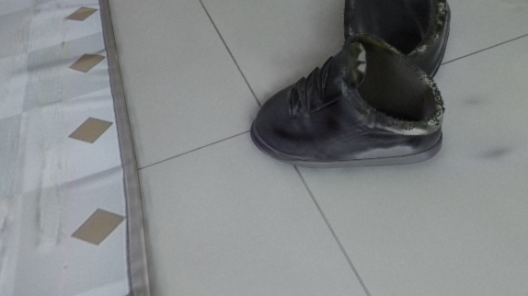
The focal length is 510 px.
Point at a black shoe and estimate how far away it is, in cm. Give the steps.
Pixel: (395, 108)
Endpoints: (267, 100), (444, 100)
Size in pixels = 444 − 267 = 177 px
True size ≈ 19.8 cm
Depth = focal length × true size ÷ size in pixels = 510 × 19.8 ÷ 177 = 57.1 cm
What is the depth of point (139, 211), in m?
0.55
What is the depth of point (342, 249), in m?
0.49
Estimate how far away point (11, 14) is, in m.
0.96
